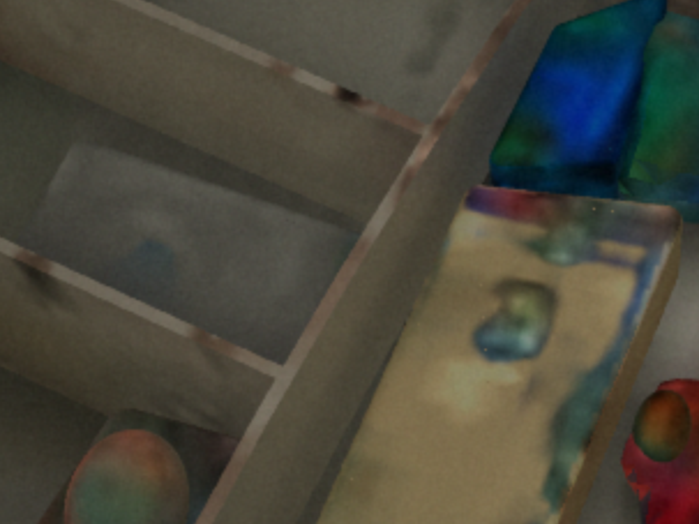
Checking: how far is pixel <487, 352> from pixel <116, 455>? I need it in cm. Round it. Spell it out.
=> five centimetres
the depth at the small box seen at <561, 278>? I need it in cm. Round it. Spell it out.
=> forty-eight centimetres
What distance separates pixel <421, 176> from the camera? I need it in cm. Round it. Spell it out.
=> forty-seven centimetres
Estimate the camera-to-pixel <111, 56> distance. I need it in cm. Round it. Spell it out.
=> fifty centimetres
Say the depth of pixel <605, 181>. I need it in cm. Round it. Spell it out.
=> forty-nine centimetres
